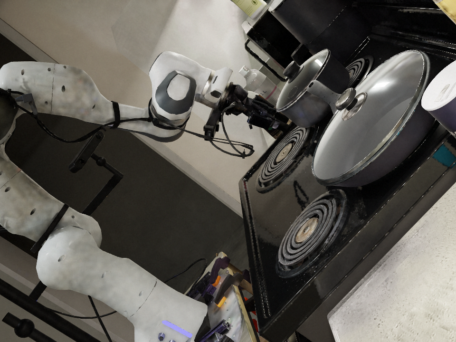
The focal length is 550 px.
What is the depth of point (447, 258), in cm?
71.7
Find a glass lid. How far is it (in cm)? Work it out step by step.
Position in the image: (357, 115)
Edges: (314, 177), (419, 51)
Size in pixels = √((419 − 314)² + (177 − 51)²) = 164 px
Actual size ≈ 26.4 cm
Depth = focal length × actual size ÷ size in pixels = 550 × 26.4 ÷ 164 = 88.5 cm
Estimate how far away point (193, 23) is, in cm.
227.4
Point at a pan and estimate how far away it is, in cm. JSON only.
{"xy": [410, 139], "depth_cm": 81.3}
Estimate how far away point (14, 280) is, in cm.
254.4
